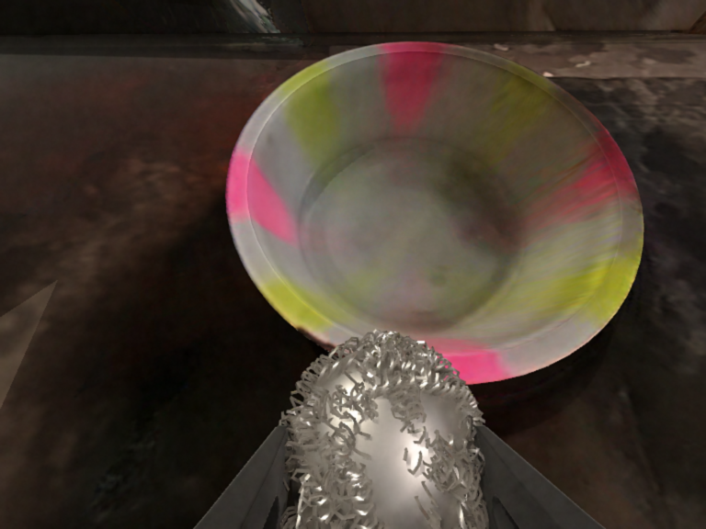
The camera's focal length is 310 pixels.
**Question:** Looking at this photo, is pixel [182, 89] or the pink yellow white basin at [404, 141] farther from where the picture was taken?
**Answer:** pixel [182, 89]

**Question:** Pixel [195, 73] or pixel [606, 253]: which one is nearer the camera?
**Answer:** pixel [606, 253]

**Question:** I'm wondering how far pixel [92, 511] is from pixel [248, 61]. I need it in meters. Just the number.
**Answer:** 0.534

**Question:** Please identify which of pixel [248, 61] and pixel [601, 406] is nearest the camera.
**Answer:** pixel [601, 406]

